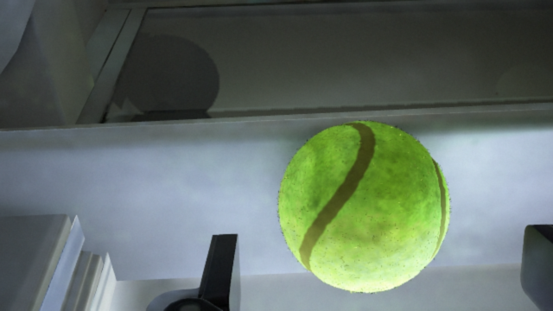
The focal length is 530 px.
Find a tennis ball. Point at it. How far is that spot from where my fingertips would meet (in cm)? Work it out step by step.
Where the fingertips would meet: pixel (372, 240), depth ~ 17.0 cm
Tennis ball: pixel (334, 212), depth ~ 17.2 cm
Ahead = object depth - fingertip depth = 17.2 - 17.0 = 0.2 cm
Right of the fingertips ~ -1.2 cm
Down from the fingertips ~ -0.9 cm
Straight-line distance = sqrt(ahead**2 + right**2 + down**2) = sqrt(0.2**2 + (-1.2)**2 + (-0.9)**2) = 1.5 cm
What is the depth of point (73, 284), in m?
0.240
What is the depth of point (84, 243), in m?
0.253
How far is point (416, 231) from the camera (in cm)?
17.2
